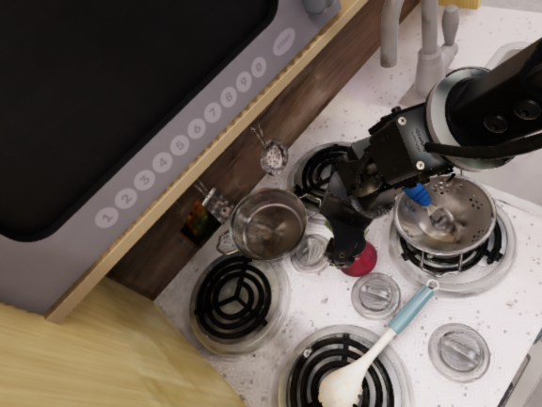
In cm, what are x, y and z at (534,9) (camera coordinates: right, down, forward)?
(100.5, -73.9, 135.5)

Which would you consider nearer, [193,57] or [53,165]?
[53,165]

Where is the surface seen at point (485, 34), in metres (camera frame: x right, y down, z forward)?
(0.334, -0.263, 0.557)

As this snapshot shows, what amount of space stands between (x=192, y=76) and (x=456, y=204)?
1.024 feet

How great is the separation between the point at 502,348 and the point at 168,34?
385 mm

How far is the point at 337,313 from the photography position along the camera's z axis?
411 mm

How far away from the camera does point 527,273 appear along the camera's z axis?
1.190 ft

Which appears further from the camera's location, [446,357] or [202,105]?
[446,357]

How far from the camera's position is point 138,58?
210 millimetres

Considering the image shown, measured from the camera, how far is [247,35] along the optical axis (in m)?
0.254

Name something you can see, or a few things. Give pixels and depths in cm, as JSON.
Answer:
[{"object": "silver pot", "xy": [278, 236], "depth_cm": 47.5}, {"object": "tap spout", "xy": [389, 16], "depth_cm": 37.9}, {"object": "blue handled spoon", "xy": [441, 219], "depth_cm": 39.0}, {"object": "stove knob", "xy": [468, 350], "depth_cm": 32.9}, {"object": "white pasta spoon", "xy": [341, 382], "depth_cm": 33.6}]

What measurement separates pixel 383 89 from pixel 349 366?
1.369 feet

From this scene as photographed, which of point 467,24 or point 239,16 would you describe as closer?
point 239,16

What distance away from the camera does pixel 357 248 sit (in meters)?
0.333

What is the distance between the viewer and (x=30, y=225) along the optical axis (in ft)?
0.687

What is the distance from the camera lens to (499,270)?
0.362 metres

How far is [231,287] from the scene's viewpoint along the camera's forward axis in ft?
1.539

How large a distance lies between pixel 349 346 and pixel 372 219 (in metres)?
0.163
